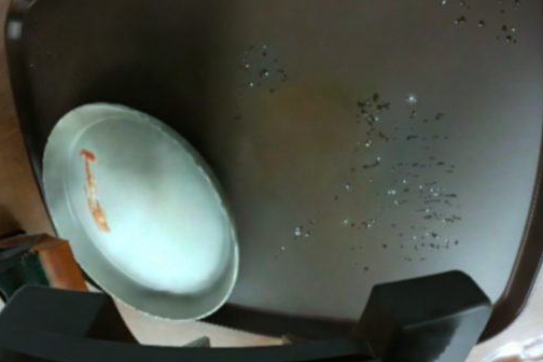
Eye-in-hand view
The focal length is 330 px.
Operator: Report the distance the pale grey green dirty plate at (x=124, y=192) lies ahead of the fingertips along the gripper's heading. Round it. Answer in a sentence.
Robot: The remaining forward travel before the fingers are even with the pale grey green dirty plate at (x=124, y=192) is 12 centimetres.
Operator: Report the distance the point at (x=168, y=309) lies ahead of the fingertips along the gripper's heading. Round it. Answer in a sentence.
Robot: The remaining forward travel before the fingers are even with the point at (x=168, y=309) is 10 centimetres.
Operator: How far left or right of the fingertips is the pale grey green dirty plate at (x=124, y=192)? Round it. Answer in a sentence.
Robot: The left/right gap between the gripper fingers and the pale grey green dirty plate at (x=124, y=192) measures 9 centimetres left.
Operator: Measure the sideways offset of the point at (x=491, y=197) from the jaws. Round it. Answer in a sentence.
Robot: I need to move sideways to line up with the point at (x=491, y=197), and the move is 14 centimetres right.
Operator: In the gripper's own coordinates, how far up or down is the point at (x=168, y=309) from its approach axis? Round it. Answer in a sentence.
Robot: The up/down offset of the point at (x=168, y=309) from the tool axis, in the gripper's frame, is 8 centimetres down.
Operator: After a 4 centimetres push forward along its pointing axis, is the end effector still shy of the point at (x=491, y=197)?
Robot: No
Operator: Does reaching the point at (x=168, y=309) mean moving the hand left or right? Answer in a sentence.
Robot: In this image, the point at (x=168, y=309) sits on the gripper's left.
